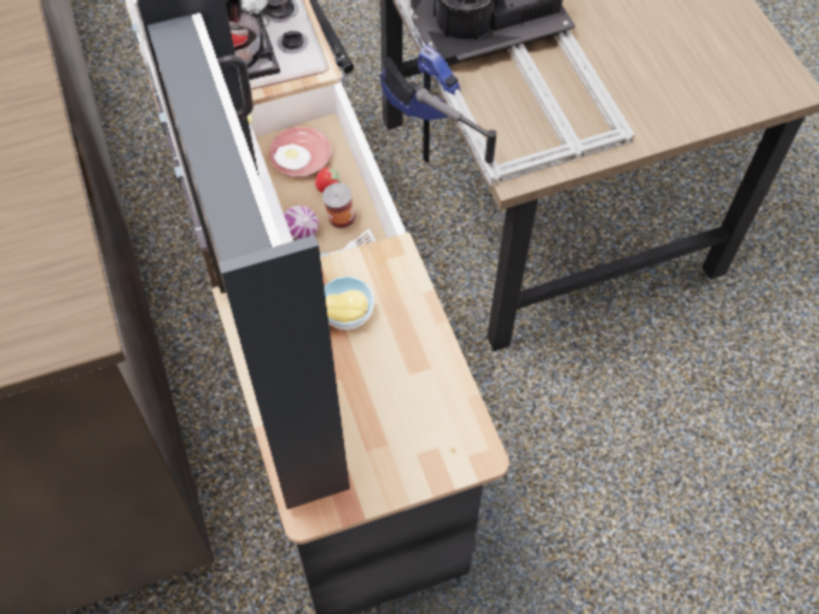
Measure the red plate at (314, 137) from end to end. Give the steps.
True size ≈ 10.0 cm
Edges: (268, 151), (330, 151)
Apparent size = 330 - 268 = 62 px
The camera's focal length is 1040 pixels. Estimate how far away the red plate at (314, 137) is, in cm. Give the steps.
Distance from the camera = focal length × true size / apparent size = 1040 × 10.0 / 62 = 167.7 cm
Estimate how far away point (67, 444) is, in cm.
129.6
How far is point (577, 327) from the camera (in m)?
2.018
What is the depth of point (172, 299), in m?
2.073
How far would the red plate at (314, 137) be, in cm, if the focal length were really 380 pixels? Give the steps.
Distance from the camera = focal length × true size / apparent size = 380 × 10.0 / 62 = 61.3 cm
